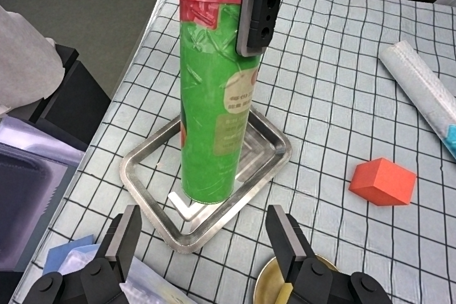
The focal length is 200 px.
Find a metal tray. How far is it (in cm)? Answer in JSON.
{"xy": [261, 164], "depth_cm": 34.4}
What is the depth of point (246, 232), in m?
0.308
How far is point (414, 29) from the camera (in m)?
0.449
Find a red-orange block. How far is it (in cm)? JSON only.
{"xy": [397, 188], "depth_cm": 28.0}
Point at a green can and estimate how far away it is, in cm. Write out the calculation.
Position in the image: (221, 112)
Opposite edges: (180, 102), (251, 101)
Apparent span = √((251 − 180)² + (102 − 101)²) = 71 px
True span ≈ 6.2 cm
Distance = focal length × true span ÷ apparent span = 200 × 6.2 ÷ 71 = 17.5 cm
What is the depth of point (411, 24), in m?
0.454
